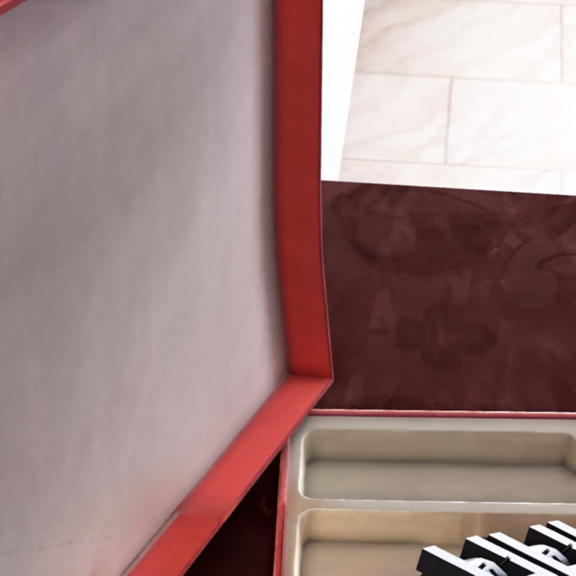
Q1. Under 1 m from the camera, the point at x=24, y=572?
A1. Yes.

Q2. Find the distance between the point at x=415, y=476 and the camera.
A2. It's 0.726 m away.

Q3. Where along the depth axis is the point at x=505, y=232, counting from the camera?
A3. The camera is 0.846 m from the point at x=505, y=232.

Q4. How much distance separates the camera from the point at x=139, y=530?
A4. That's 0.639 m.

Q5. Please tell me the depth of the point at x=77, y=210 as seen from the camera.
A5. Maybe 0.561 m.

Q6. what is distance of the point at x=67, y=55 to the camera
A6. Around 0.539 m.

